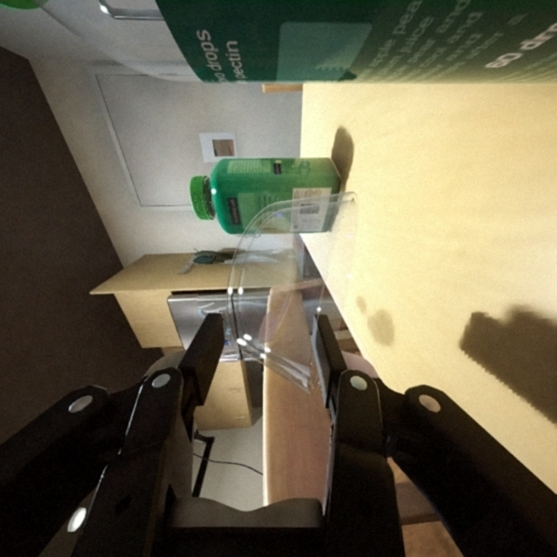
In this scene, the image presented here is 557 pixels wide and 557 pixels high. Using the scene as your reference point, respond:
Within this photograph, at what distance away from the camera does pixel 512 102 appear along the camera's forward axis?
72 millimetres

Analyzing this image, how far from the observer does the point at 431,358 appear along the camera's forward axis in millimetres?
113

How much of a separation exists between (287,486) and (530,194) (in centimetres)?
27.7

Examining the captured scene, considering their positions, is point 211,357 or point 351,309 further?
point 351,309

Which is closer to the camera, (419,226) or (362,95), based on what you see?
(419,226)

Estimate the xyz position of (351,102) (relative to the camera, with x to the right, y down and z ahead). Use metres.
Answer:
(0.078, -0.189, 0.204)

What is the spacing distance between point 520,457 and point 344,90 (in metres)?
0.323

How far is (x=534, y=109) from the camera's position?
6.6cm

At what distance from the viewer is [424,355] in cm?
11.8

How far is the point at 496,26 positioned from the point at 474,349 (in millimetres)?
109

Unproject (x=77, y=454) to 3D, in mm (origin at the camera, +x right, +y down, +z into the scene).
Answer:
(-65, 57, 62)

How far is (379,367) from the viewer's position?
168mm

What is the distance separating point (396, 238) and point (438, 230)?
0.114 feet

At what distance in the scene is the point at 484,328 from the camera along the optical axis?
84mm

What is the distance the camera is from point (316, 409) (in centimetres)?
25.1

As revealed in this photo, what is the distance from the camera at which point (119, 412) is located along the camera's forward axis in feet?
0.191

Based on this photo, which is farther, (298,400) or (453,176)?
(298,400)

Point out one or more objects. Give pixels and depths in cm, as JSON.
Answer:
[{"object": "clear bowl", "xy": [298, 251], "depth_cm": 9.6}]
